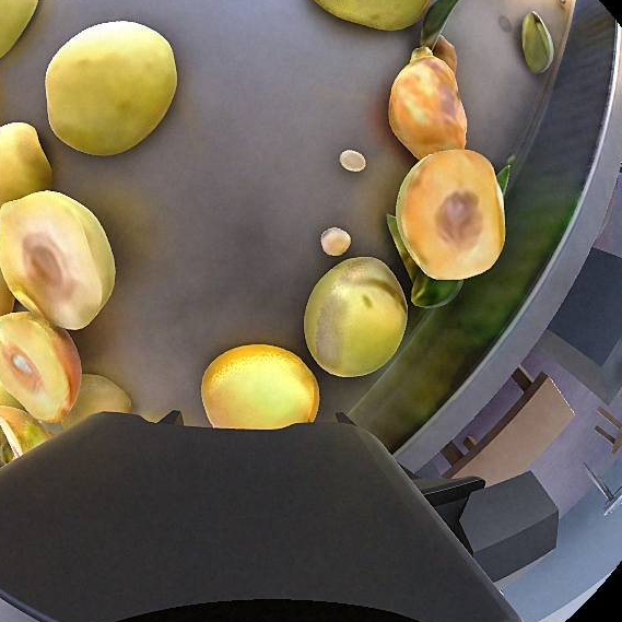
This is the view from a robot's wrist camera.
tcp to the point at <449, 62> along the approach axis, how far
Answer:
approximately 1.4 cm
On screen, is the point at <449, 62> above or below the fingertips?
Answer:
above
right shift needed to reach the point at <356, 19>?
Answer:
yes
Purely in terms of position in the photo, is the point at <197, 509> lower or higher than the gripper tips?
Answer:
lower
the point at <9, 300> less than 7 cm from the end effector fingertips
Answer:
no
